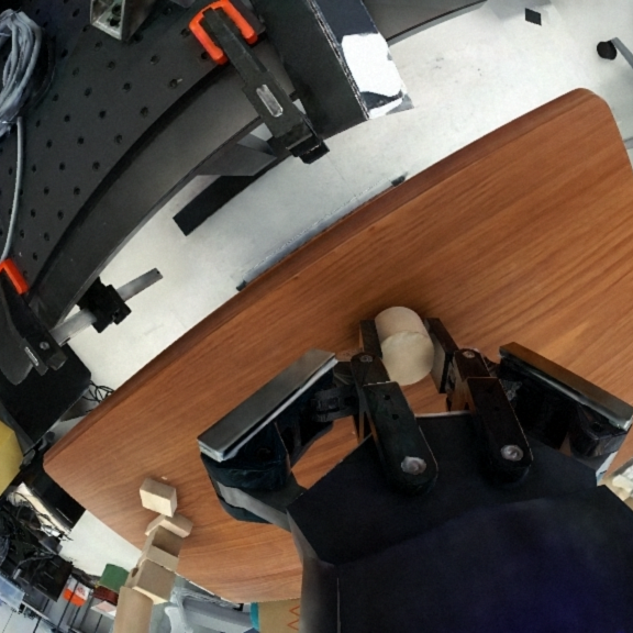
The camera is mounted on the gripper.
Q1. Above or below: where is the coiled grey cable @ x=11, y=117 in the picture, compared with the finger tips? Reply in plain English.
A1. In the picture, the coiled grey cable @ x=11, y=117 is above the finger tips.

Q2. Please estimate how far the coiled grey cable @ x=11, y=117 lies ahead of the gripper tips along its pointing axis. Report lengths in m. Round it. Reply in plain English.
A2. About 0.03 m, forward only.

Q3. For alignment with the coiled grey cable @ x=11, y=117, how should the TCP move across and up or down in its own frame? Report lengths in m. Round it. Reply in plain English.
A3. The gripper should go 0.28 m left and 0.16 m up.

